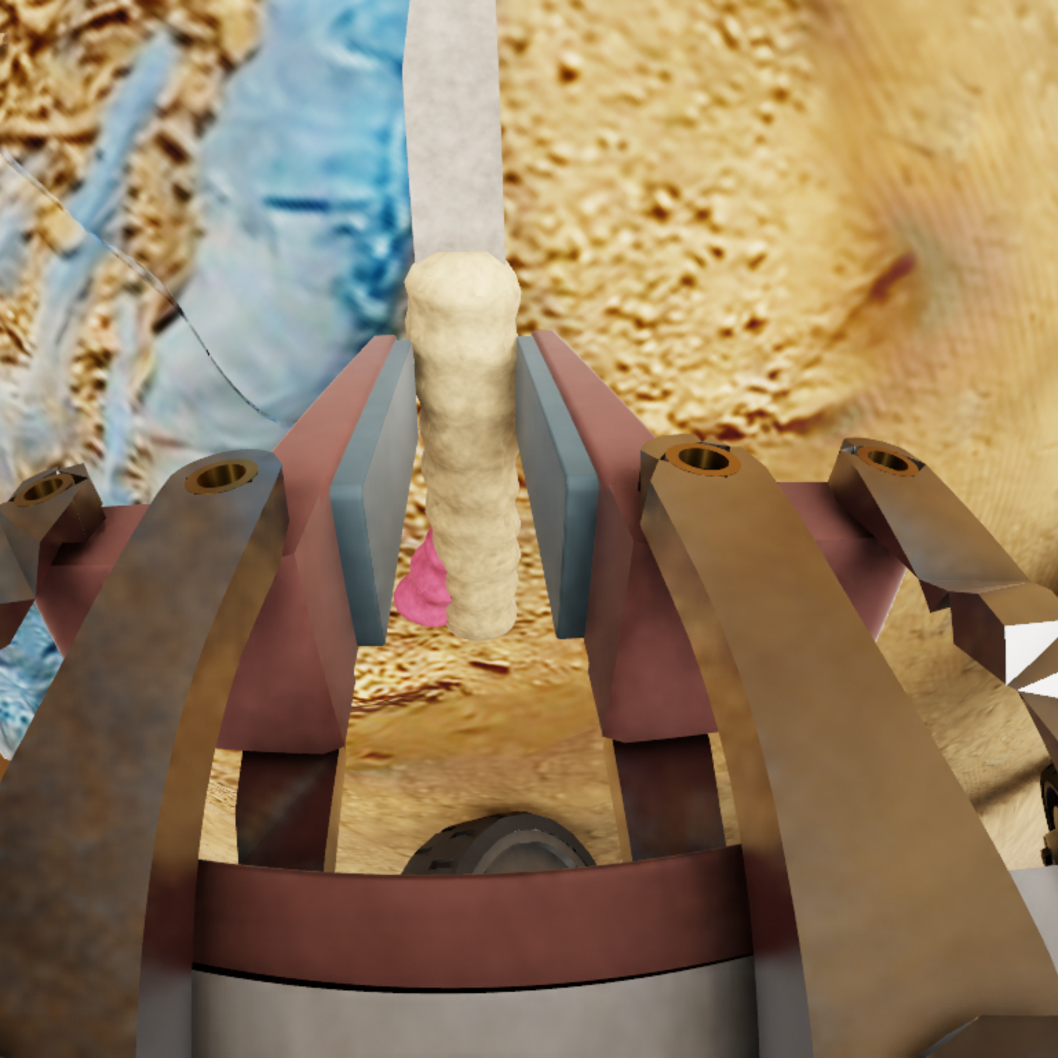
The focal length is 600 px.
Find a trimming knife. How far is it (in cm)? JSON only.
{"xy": [470, 502], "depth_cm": 12.0}
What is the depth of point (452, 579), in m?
0.139
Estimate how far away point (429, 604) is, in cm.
14.9
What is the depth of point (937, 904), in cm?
1.3
